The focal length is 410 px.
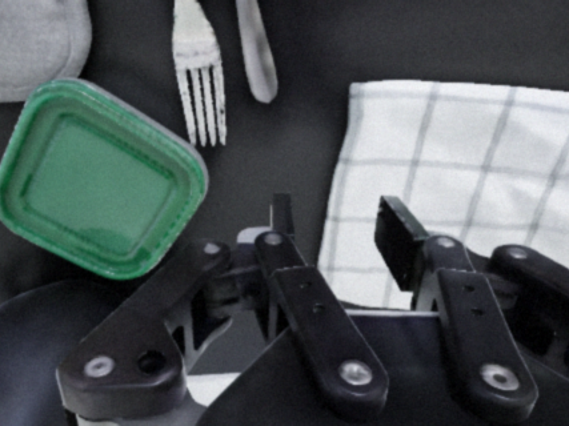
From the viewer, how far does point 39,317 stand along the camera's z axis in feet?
0.671

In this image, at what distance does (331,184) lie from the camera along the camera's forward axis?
236 millimetres

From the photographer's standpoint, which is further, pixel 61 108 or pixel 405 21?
pixel 405 21

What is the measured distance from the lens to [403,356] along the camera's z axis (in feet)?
0.285

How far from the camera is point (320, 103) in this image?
214 millimetres

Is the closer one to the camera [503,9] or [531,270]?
[531,270]

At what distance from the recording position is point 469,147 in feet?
0.734

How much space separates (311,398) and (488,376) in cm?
3.2

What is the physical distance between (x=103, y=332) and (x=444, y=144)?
194mm

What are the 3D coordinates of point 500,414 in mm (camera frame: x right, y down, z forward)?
(36, 34, 71)

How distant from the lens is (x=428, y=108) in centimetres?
21.2

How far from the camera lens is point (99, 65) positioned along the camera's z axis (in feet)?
0.654

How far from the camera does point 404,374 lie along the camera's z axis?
8.2 cm

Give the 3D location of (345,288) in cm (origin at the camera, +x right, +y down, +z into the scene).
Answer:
(3.8, 4.8, 26.2)

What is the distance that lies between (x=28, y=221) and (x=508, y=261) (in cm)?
21.0

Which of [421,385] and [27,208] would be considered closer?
[421,385]

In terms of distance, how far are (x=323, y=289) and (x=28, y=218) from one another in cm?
17.5
